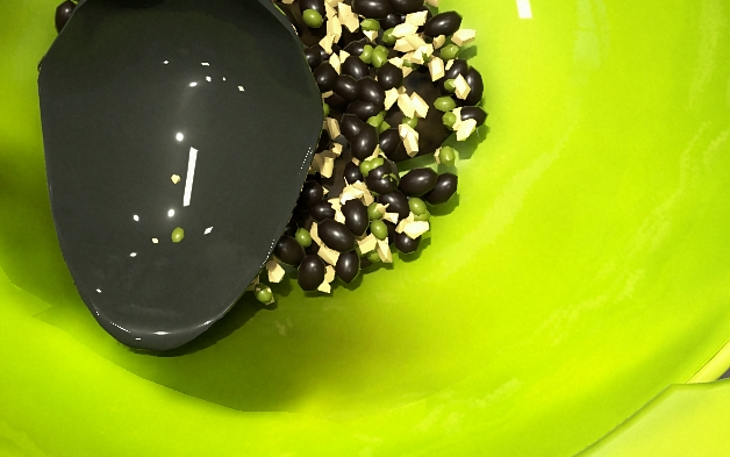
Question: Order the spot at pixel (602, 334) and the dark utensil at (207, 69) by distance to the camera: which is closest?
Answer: The spot at pixel (602, 334) is closer.

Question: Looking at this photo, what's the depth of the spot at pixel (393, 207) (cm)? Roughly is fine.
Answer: 21 cm from the camera.

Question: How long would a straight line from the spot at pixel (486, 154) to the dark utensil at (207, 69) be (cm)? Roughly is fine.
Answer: 6 cm or so.

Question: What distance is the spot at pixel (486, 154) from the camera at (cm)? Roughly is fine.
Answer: Roughly 22 cm from the viewpoint.

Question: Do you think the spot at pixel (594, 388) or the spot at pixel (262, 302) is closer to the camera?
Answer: The spot at pixel (594, 388) sits closer.

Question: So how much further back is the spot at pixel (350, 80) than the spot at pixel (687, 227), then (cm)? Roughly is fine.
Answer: 4 cm farther.

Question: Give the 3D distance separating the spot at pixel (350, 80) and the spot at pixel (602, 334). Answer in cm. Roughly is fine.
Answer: Around 8 cm.

